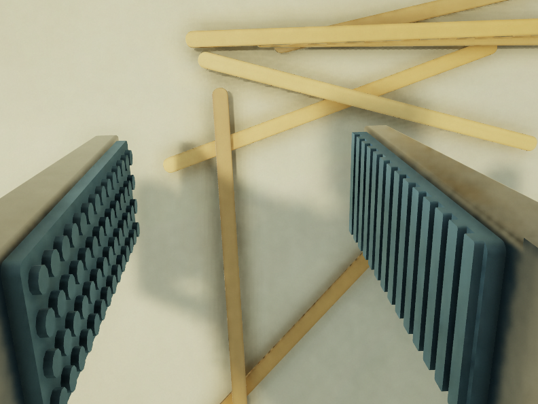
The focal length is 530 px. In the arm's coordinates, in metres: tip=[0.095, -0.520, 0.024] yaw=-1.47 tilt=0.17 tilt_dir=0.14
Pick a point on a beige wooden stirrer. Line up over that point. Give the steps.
Beige wooden stirrer: pixel (447, 30)
Going straight down, the gripper lands at: (241, 163)
Gap right in the picture ≈ 0.063 m
Gap up in the picture ≈ 0.038 m
Picture right, in the arm's axes = (cos(yaw), sin(yaw)) = (cos(-1.47), sin(-1.47)) = (0.101, -0.995)
Picture up, in the arm's axes = (-sin(yaw), cos(yaw)) = (0.995, 0.101)
Move = gap right · picture right + gap up · picture up = 0.063 · (0.101, -0.995) + 0.038 · (0.995, 0.101) = (0.044, -0.059) m
Target = tip + move = (0.095, -0.520) + (0.044, -0.059) = (0.139, -0.579) m
Length of the move = √(0.044² + (-0.059)²) = 0.074 m
Lined up before moving (within 0.02 m)? 0.074 ≥ 0.02, so no
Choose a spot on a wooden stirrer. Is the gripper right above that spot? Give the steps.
Wooden stirrer: pixel (276, 353)
Going straight down, the gripper lands at: (241, 163)
Gap right in the picture ≈ 0.010 m
Gap up in the picture ≈ -0.063 m
Picture right, in the arm's axes = (cos(yaw), sin(yaw)) = (cos(-1.47), sin(-1.47)) = (0.101, -0.995)
Picture up, in the arm's axes = (-sin(yaw), cos(yaw)) = (0.995, 0.101)
Move = gap right · picture right + gap up · picture up = 0.010 · (0.101, -0.995) + (-0.063) · (0.995, 0.101) = (-0.062, -0.016) m
Target = tip + move = (0.095, -0.520) + (-0.062, -0.016) = (0.033, -0.536) m
Length of the move = √((-0.062)² + (-0.016)²) = 0.064 m
Lined up (within 0.02 m)? 0.064 ≥ 0.02, so no
